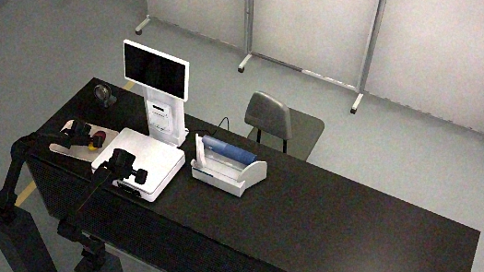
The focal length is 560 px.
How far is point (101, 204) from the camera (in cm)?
293.4
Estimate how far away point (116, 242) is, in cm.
320.8
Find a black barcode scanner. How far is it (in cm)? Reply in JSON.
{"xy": [105, 100], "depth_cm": 308.9}
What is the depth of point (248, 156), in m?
2.727
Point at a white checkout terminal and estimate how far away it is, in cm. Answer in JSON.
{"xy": [166, 76], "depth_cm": 259.6}
